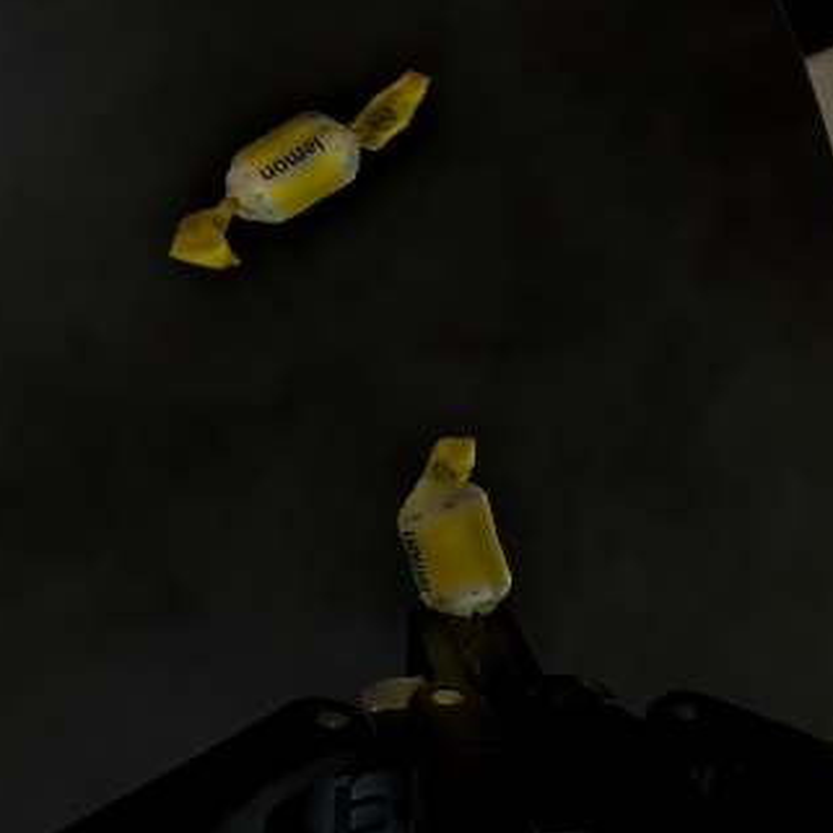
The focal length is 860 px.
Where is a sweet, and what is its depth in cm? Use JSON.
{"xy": [442, 504], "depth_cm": 15.1}
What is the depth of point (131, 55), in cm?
16.0
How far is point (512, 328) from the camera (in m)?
0.178
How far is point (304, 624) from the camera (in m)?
0.196
